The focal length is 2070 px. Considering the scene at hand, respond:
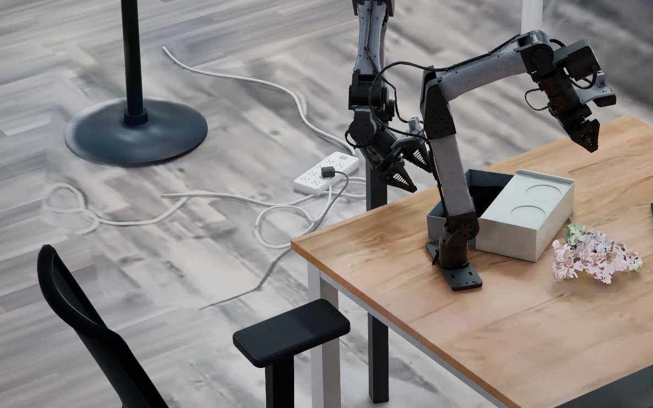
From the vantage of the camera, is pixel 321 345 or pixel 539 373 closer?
pixel 539 373

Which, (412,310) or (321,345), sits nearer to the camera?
(412,310)

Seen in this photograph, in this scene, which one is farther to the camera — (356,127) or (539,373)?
(356,127)

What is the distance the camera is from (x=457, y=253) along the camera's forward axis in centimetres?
446.3

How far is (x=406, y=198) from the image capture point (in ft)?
15.698

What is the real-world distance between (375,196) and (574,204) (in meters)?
0.550

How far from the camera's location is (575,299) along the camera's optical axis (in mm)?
4390

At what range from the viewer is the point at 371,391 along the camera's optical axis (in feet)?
17.585

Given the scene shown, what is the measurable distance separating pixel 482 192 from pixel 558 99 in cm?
45.6

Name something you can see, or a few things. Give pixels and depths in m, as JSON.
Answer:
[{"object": "white power strip", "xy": [321, 182], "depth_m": 6.314}, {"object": "drawer box", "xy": [505, 224], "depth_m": 4.507}]

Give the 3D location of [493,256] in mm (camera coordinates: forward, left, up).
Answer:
(4548, -366, -116)

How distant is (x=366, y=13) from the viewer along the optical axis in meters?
4.717

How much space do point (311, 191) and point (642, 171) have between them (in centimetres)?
163.3

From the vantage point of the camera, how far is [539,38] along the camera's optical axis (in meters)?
4.248

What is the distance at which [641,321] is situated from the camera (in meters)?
4.309

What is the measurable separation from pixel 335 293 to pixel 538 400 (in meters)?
0.747

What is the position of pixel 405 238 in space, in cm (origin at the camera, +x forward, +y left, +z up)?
(462.7, -17.6, -7.7)

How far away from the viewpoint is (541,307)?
436.6 centimetres
